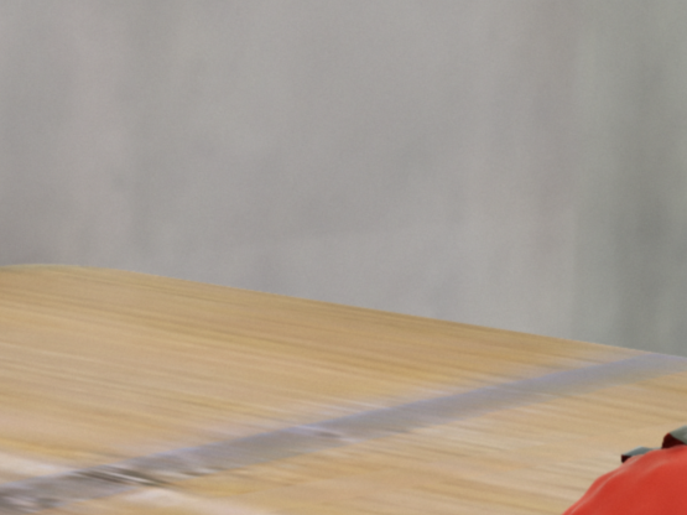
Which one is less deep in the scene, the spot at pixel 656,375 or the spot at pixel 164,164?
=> spot at pixel 656,375
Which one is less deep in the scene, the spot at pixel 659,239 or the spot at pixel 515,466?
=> spot at pixel 515,466
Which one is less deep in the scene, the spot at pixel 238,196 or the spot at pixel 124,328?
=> spot at pixel 124,328
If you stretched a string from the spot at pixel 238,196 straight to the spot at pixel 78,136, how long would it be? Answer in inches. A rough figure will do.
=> 3
